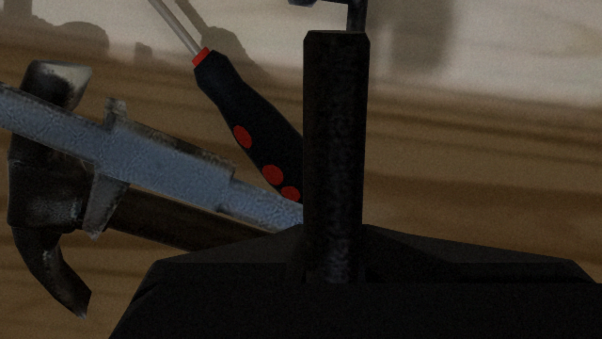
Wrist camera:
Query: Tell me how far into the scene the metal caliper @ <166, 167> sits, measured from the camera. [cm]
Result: 22.7 centimetres.
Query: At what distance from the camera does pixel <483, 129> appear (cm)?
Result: 25.3 centimetres.
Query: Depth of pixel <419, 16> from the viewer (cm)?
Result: 23.6 centimetres.
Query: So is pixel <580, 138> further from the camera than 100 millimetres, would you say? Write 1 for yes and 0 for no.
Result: 1
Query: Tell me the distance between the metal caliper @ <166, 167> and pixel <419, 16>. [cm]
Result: 13.9 centimetres.
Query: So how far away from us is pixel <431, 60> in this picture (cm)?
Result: 24.3 centimetres.
